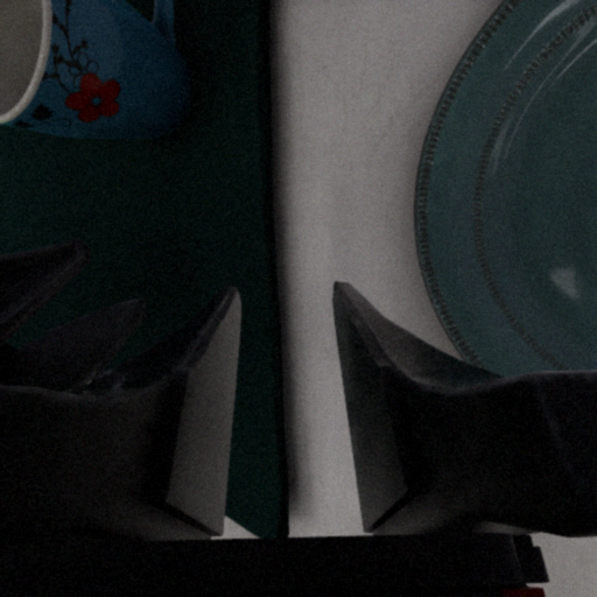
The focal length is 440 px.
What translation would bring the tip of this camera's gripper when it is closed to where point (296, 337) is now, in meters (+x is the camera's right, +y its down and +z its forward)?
(0.003, 0.030, 0.121)

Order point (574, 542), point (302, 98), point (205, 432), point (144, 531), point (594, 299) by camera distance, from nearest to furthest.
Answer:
point (144, 531) < point (205, 432) < point (594, 299) < point (574, 542) < point (302, 98)

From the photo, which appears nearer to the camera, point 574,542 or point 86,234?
point 574,542

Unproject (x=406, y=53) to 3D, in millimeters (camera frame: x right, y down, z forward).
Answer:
(53, -121, 216)

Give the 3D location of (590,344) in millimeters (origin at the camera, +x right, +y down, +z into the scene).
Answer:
(123, 19, 185)

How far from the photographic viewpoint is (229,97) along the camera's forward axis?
0.252 meters

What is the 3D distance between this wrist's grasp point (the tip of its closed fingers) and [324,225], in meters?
0.111

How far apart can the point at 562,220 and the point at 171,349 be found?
172mm

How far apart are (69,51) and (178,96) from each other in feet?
0.249

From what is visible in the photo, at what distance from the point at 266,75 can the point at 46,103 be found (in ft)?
0.366

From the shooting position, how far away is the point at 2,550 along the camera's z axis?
1.14 inches

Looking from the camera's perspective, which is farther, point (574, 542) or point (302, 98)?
point (302, 98)

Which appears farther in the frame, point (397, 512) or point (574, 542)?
point (574, 542)

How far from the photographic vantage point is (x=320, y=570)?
0.028 metres

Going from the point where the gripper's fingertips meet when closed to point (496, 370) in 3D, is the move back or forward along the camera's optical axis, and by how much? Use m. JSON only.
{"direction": "forward", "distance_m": 0.048}

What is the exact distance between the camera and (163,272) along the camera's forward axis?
306mm

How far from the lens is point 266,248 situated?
9.76 inches

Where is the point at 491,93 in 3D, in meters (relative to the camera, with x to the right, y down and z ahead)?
(0.081, -0.086, 0.184)

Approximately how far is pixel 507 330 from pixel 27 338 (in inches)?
15.56

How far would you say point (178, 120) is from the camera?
0.273 metres

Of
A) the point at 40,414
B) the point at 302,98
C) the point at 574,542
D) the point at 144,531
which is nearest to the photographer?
the point at 40,414

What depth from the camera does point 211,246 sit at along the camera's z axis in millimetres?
279

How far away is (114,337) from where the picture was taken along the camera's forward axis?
0.224m

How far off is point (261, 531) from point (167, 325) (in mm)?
147

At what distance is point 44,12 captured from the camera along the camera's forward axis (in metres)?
0.178

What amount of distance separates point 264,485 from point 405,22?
0.263 m

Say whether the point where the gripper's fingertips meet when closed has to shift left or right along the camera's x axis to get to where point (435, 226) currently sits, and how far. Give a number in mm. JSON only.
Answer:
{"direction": "right", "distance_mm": 66}
